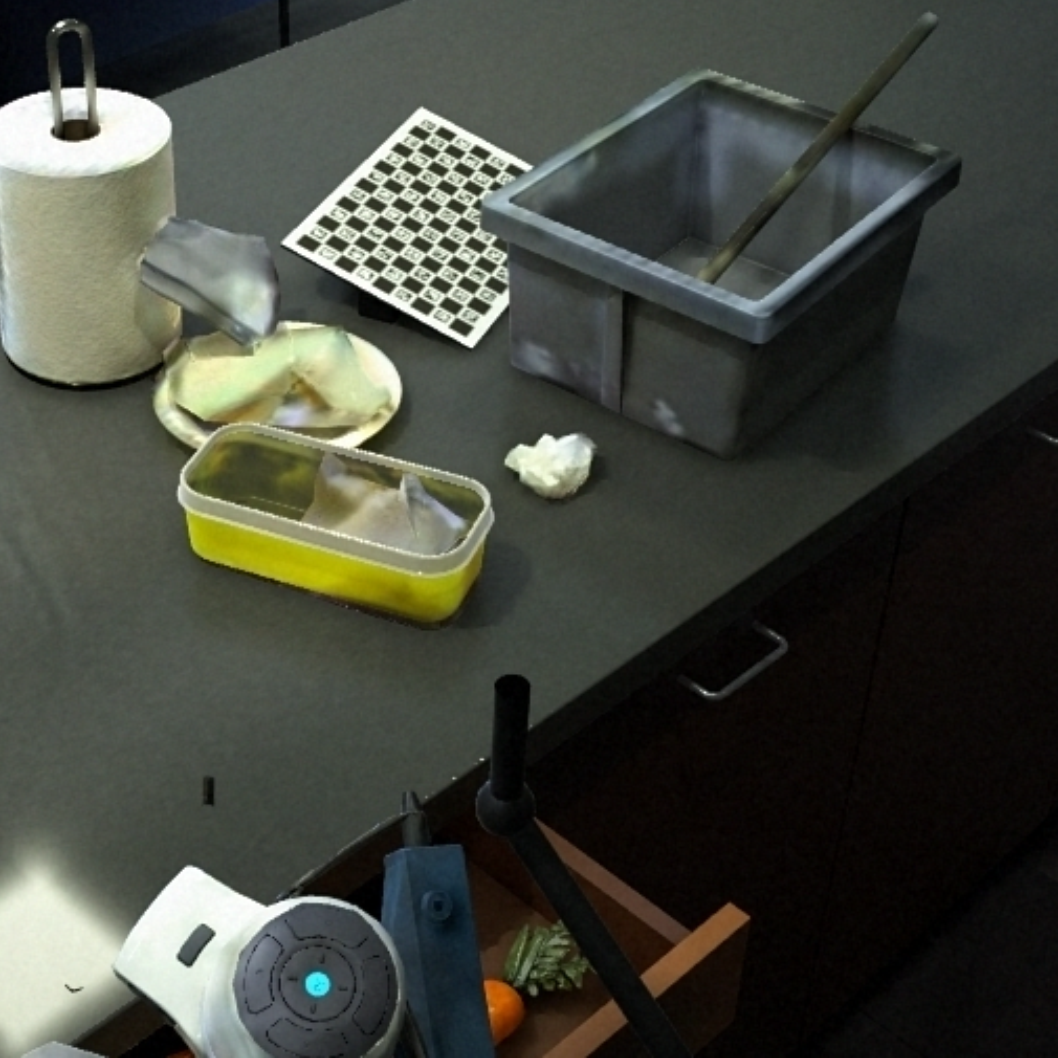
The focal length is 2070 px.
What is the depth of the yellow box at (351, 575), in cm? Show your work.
True span ~ 21.5 cm
Edges: (201, 560), (477, 588)
Span in pixels = sqrt((477 - 201)**2 + (588 - 560)**2) = 277 px
Distance = focal length * true span / span in pixels = 2070 * 21.5 / 277 = 160.7 cm
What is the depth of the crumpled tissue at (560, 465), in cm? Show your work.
True span ~ 5.0 cm
Edges: (537, 442), (580, 485)
Span in pixels = sqrt((580 - 537)**2 + (485 - 442)**2) = 61 px
Distance = focal length * true span / span in pixels = 2070 * 5.0 / 61 = 169.7 cm
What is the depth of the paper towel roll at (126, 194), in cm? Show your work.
True span ~ 24.1 cm
Edges: (113, 90), (148, 370)
Span in pixels = sqrt((148 - 113)**2 + (370 - 90)**2) = 282 px
Distance = focal length * true span / span in pixels = 2070 * 24.1 / 282 = 176.9 cm
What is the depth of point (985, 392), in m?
1.80
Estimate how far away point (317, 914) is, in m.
0.86
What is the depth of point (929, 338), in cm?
186.6
